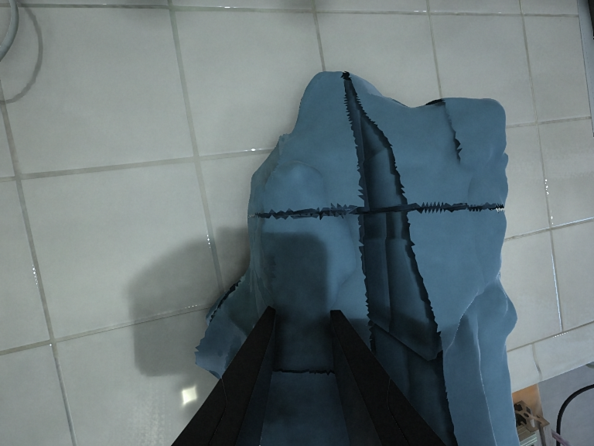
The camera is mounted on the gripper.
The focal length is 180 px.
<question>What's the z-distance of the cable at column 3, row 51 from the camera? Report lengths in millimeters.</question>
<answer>104 mm</answer>
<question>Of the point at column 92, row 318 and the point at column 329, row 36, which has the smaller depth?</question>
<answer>The point at column 92, row 318</answer>
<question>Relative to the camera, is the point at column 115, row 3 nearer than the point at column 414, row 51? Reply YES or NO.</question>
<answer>YES</answer>
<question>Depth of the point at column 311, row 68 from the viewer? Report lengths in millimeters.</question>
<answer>151 mm</answer>
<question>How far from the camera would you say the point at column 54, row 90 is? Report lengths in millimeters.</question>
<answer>122 mm</answer>
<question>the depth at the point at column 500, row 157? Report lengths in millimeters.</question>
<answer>109 mm</answer>
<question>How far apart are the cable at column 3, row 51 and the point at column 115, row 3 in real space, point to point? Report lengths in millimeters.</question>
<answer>74 mm</answer>
